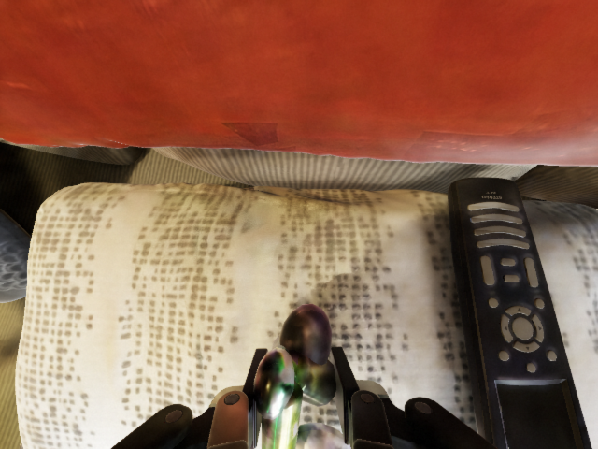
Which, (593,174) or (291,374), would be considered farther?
(593,174)

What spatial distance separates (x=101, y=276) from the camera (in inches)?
6.60

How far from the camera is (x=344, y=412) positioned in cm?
8.6

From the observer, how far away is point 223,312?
0.149 meters

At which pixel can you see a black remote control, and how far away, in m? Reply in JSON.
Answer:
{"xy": [544, 410], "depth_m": 0.125}

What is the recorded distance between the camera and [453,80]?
0.221 feet

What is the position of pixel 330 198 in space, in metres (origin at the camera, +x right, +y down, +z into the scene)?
(0.030, -0.025, 0.201)

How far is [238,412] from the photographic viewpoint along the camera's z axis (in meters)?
0.072

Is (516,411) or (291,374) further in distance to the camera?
(516,411)

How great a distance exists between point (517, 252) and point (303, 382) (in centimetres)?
16.7

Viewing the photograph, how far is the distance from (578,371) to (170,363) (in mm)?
296

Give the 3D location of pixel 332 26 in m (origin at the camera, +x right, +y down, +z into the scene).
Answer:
(0.010, -0.062, 0.065)

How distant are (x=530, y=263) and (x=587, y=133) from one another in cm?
10.0

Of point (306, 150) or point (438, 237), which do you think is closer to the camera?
point (306, 150)

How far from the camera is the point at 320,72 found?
78mm

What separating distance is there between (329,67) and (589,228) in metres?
0.268

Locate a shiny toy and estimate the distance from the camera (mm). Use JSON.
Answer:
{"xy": [288, 366], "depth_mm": 85}

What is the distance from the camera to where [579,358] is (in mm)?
150

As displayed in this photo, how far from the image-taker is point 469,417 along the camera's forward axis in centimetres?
14.0
